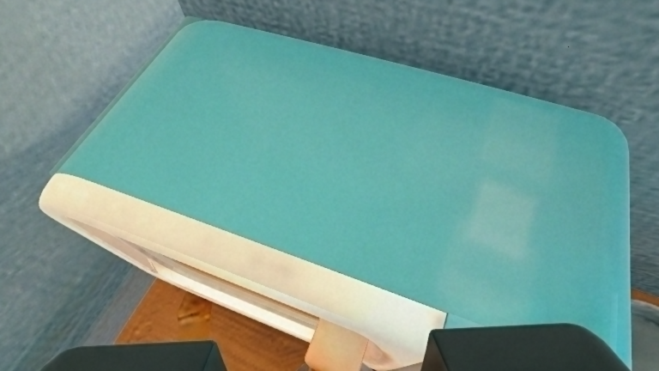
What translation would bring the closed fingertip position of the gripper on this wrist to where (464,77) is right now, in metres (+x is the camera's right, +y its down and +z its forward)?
(0.061, -0.124, 0.021)

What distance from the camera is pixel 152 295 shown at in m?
0.251

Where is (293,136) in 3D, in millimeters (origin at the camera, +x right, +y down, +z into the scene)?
(-13, -17, 124)

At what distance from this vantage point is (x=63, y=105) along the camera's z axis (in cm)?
25.5

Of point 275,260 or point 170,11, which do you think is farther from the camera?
point 170,11

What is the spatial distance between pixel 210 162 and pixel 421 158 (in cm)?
7.0

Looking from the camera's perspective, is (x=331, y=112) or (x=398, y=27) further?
(x=398, y=27)

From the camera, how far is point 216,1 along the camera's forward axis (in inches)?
7.19

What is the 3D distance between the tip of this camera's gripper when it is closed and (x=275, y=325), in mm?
76

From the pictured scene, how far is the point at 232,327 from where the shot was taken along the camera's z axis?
0.789 feet

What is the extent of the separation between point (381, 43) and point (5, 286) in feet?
0.961

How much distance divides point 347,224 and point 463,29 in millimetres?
97

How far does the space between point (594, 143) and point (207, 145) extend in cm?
13.1

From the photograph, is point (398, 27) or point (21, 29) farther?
point (21, 29)

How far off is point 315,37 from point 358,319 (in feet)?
0.449

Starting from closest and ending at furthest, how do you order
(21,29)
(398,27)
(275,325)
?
(398,27) < (275,325) < (21,29)

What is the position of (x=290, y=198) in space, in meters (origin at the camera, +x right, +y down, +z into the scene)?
(-0.012, 0.004, 0.112)

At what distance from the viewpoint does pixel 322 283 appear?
100 mm

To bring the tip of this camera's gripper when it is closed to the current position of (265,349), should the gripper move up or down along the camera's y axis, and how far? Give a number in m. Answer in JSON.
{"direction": "down", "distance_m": 0.032}

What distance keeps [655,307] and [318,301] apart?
167 millimetres

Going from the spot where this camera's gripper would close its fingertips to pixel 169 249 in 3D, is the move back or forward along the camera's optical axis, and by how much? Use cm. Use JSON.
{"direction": "back", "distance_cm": 3.5}

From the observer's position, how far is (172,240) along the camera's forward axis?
10.8 cm

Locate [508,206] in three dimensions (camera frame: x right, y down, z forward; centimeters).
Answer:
(5.5, 0.6, 11.0)

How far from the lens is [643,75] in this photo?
5.27 inches

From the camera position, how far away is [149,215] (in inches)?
4.38

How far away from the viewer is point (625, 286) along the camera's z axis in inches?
4.10

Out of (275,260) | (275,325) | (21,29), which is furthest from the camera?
(21,29)
